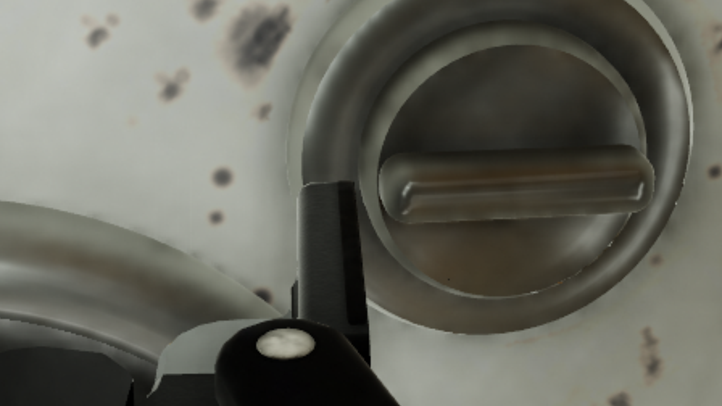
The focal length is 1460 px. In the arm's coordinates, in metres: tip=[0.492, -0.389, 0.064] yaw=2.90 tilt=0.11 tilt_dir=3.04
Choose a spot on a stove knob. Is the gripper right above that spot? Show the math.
Stove knob: pixel (508, 123)
Where the gripper would land: (542, 208)
Gap right in the picture ≈ -0.004 m
Gap up in the picture ≈ 0.011 m
Picture right, in the arm's axes = (cos(yaw), sin(yaw)) = (cos(2.90), sin(2.90)) = (-0.971, 0.239)
Picture up, in the arm's axes = (-sin(yaw), cos(yaw)) = (-0.239, -0.971)
Move = gap right × picture right + gap up × picture up = -0.004 × (-0.971, 0.239) + 0.011 × (-0.239, -0.971) = (0.001, -0.012) m
Goal = tip + move = (0.492, -0.389) + (0.001, -0.012) = (0.493, -0.401) m
Length of the move = √(0.001² + (-0.012)²) = 0.012 m
Lined up (within 0.02 m)? 0.012 < 0.02, so yes
